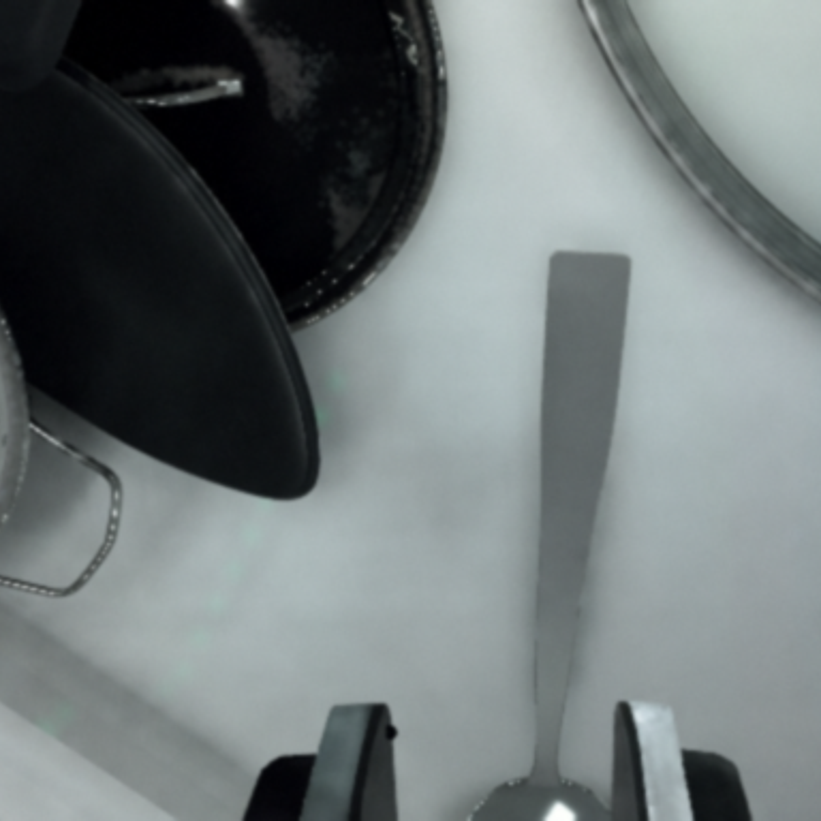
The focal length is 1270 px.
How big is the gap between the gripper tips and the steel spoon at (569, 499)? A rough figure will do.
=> The fingertips are 11 cm from the steel spoon at (569, 499).
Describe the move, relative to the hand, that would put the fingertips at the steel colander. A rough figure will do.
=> 8 cm left, 1 cm up and 7 cm forward in the gripper frame.
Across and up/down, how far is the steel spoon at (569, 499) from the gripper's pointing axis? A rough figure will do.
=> In the gripper's own frame, pointing the fingers straight at the steel spoon at (569, 499) calls for a shift of 1 cm right and 2 cm down.
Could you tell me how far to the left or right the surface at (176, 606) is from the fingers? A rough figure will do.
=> Maybe 7 cm left.
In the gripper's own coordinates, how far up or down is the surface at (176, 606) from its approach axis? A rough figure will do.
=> For the arm to point straight at the surface at (176, 606), its up/down shift in the end effector's frame is 5 cm down.
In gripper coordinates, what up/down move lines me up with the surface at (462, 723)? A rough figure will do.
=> The up/down offset of the surface at (462, 723) from the tool axis, in the gripper's frame, is 8 cm down.
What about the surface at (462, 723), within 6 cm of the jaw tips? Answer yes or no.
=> No.
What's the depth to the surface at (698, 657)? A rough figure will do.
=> Close to 28 cm.
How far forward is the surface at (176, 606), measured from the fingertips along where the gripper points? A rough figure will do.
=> 11 cm more.
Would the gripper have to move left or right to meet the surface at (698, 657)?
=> The surface at (698, 657)? right.
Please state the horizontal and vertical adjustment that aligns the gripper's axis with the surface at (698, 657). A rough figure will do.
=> Aligning the claw with the surface at (698, 657) in gripper coordinates takes 4 cm right and 6 cm down.
